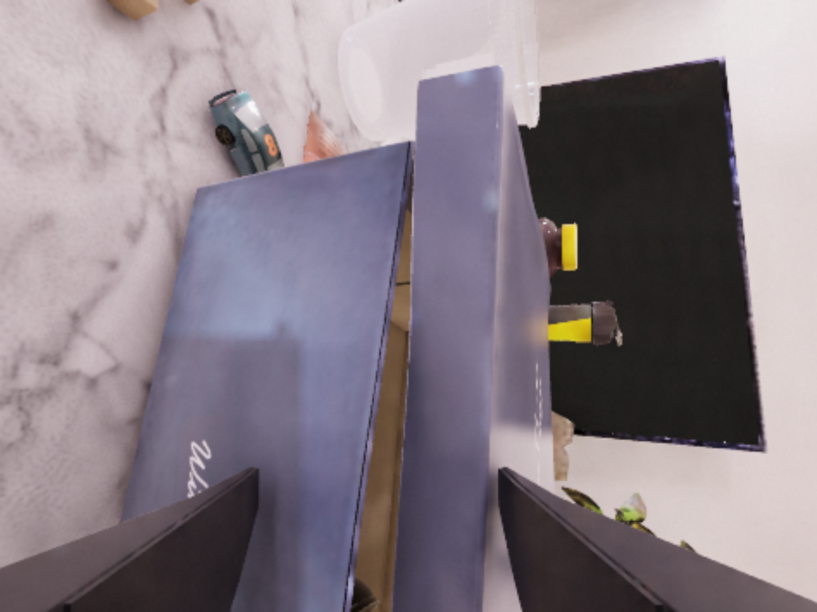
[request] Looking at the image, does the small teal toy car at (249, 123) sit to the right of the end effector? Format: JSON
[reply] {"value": false}
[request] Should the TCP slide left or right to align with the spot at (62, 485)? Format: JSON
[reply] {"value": "left"}
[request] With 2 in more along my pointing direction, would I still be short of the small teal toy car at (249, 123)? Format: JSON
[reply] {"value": true}
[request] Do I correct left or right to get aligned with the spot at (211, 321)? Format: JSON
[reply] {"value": "left"}
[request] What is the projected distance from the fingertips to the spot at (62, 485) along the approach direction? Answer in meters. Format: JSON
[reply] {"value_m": 0.030}
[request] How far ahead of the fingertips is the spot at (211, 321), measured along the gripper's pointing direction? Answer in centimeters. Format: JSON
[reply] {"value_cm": 4.7}
